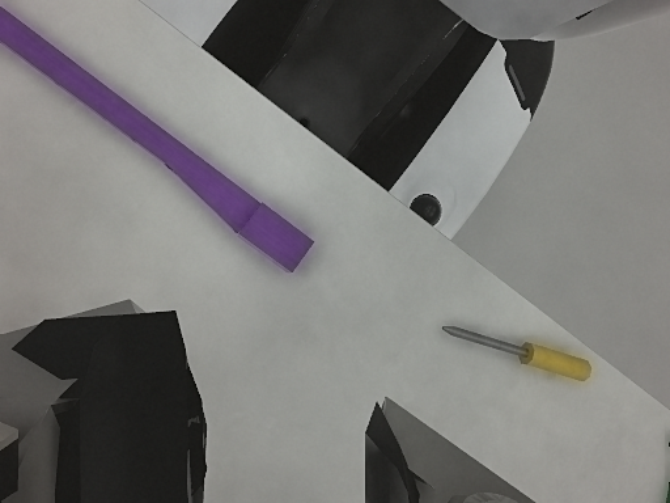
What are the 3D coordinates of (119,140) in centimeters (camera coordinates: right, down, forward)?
(-10.8, -5.5, 20.9)

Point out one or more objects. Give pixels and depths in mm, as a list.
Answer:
- purple bar (121, 114): 202 mm

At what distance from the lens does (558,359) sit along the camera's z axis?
0.862ft

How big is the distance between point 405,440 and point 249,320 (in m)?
0.172

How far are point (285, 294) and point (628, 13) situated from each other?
0.237 meters

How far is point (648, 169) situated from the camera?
4.046ft

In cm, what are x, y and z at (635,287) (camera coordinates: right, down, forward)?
(85.6, 10.3, 119.3)

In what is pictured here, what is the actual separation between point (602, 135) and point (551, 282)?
45.8 centimetres

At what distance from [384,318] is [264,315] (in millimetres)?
70

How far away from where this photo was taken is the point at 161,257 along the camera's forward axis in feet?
0.696

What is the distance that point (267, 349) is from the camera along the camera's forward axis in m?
0.225

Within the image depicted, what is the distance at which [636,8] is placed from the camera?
0.709ft

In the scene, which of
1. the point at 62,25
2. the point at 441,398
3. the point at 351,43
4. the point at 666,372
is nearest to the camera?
the point at 62,25

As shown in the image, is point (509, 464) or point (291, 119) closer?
point (291, 119)

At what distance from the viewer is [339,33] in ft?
2.009

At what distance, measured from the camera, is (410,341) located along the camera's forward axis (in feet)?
0.822

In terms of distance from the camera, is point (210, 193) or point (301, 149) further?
point (301, 149)

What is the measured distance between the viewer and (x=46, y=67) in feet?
0.638
